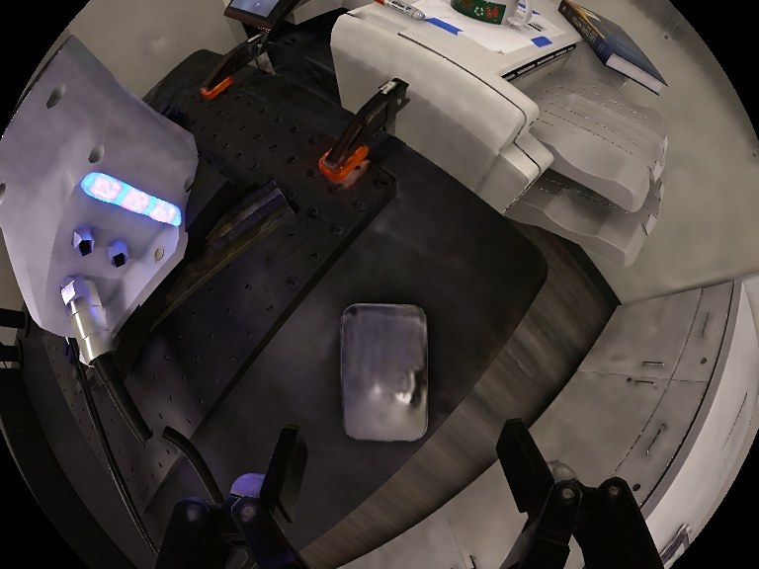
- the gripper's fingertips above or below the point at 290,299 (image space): below
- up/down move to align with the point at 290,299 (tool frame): up by 0.022 m
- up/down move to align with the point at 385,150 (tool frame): up by 0.134 m
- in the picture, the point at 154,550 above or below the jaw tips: below
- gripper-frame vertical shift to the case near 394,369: down by 0.016 m
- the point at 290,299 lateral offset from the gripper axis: left by 0.075 m
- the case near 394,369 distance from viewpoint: 0.178 m
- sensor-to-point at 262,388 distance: 0.196 m
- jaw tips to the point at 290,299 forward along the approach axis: 0.091 m
